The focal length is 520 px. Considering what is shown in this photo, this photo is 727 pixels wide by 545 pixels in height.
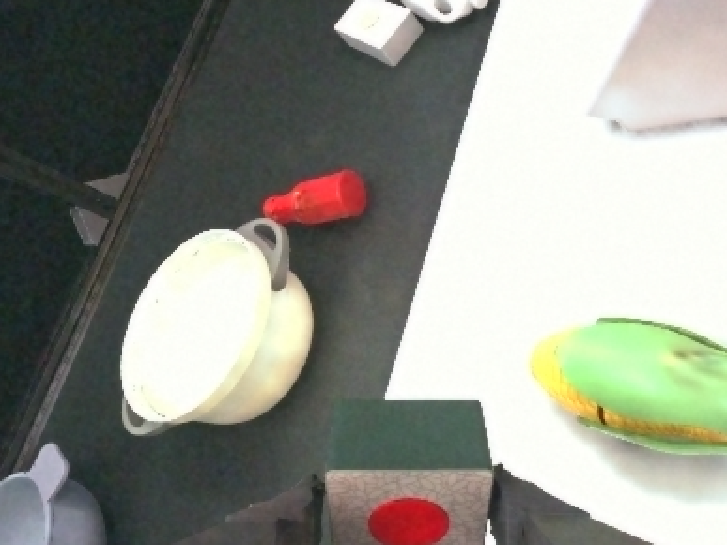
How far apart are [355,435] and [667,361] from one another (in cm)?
11.1

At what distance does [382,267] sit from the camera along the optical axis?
320 millimetres

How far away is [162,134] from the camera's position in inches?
21.97

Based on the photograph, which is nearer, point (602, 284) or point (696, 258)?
point (696, 258)

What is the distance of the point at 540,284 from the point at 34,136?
46.7cm

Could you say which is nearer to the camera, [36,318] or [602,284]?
[602,284]

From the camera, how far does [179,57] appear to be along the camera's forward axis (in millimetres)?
580

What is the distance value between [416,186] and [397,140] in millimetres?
47

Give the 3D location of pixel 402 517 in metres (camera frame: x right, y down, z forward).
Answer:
(0.010, 0.055, 0.119)

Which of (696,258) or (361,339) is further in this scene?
(361,339)

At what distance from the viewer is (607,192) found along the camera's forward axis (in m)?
0.243

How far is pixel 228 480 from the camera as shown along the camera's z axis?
33.1 cm

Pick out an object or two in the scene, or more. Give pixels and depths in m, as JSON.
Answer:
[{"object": "corn husk", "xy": [602, 361], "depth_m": 0.177}, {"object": "white toy pot", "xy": [232, 307], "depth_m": 0.387}, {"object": "sushi slice", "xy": [419, 512], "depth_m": 0.117}]

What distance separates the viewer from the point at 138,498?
374 mm

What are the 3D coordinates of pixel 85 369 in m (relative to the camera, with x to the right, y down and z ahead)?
(-0.238, 0.083, 0.479)

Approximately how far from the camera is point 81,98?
1.696ft

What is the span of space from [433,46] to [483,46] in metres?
0.045

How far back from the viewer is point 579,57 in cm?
28.1
